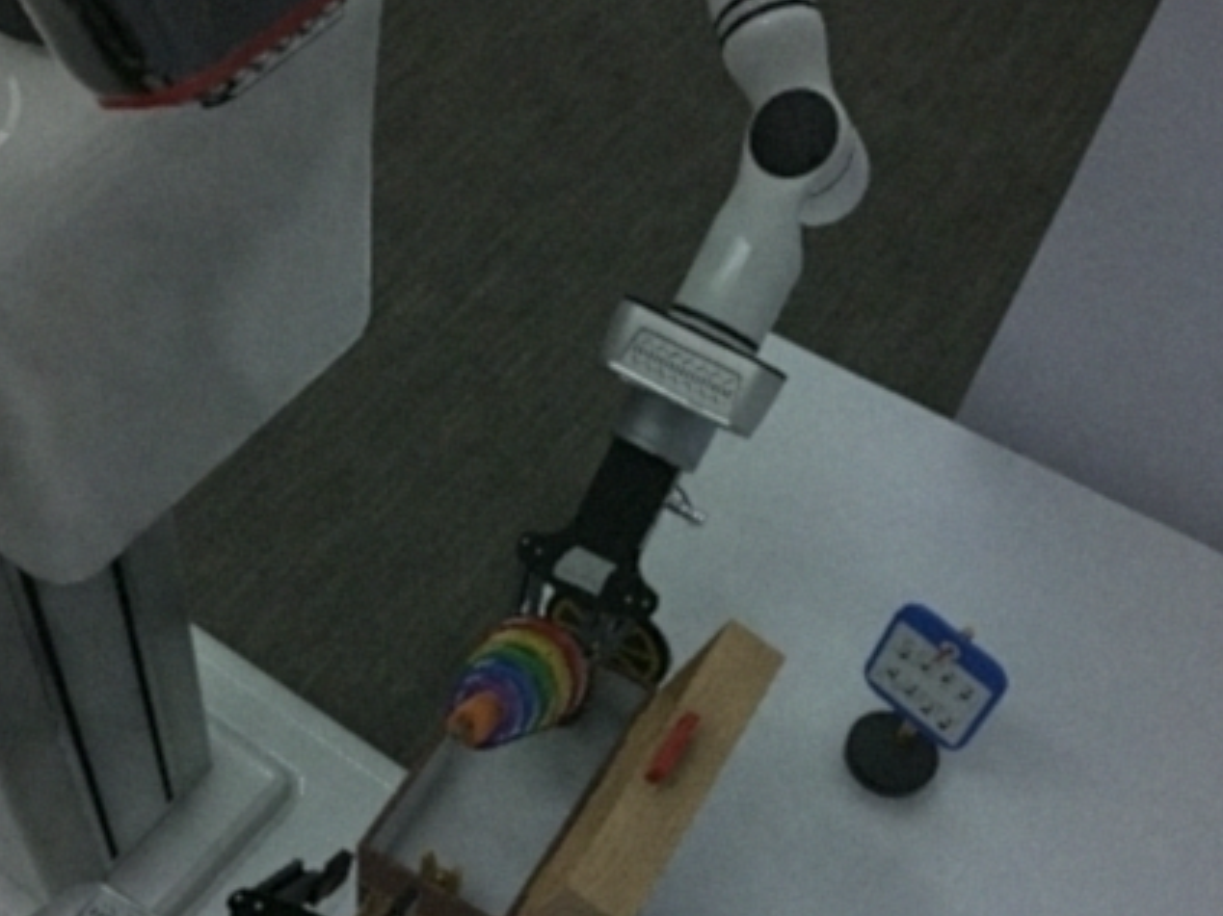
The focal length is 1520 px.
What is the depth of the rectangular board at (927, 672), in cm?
100.2
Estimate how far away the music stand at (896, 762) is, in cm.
109.0
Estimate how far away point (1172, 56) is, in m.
1.033
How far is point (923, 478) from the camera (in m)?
1.288
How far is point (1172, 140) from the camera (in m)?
1.074
